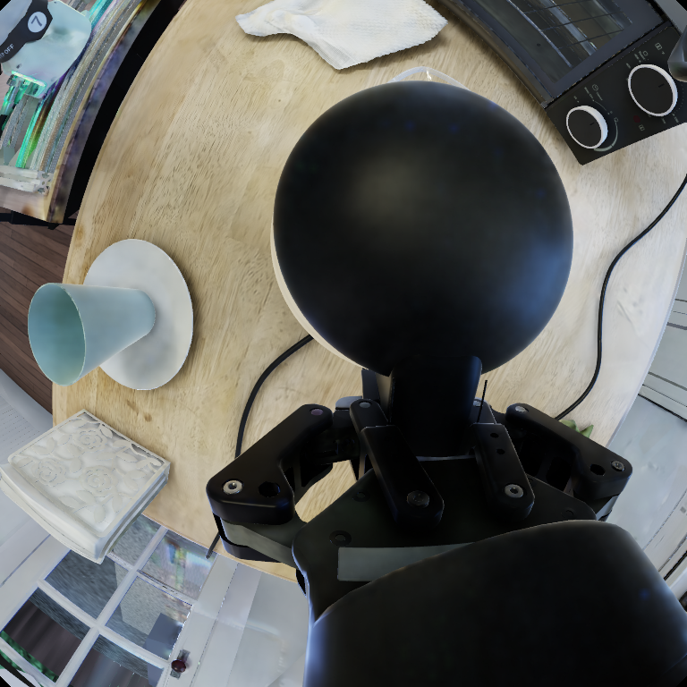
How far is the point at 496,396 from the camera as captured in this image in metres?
0.332

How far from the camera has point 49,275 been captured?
1248 millimetres

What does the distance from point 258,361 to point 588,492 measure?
0.309 m

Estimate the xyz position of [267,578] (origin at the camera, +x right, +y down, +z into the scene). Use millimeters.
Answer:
(-366, 1136, 1285)

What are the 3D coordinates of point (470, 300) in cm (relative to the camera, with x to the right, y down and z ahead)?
(3.6, -1.2, 8.9)

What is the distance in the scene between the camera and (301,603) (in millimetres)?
1214

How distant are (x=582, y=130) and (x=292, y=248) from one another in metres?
0.308

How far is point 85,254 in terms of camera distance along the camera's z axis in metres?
0.316

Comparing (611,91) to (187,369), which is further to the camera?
(187,369)

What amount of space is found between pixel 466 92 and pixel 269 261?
0.835 feet

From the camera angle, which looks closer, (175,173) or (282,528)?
(282,528)

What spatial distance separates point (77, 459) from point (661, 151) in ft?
2.822

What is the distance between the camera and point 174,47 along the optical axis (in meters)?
0.254

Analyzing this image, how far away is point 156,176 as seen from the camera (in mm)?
295

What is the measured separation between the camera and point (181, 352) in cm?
32.0

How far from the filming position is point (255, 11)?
0.768 feet

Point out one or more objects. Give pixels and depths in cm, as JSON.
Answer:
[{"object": "light green cup", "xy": [97, 317], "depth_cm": 21.7}, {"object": "black power cord", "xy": [246, 411], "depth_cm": 33.9}, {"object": "white napkin holder", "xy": [97, 518], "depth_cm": 23.5}]

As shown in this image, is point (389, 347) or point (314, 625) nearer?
point (314, 625)
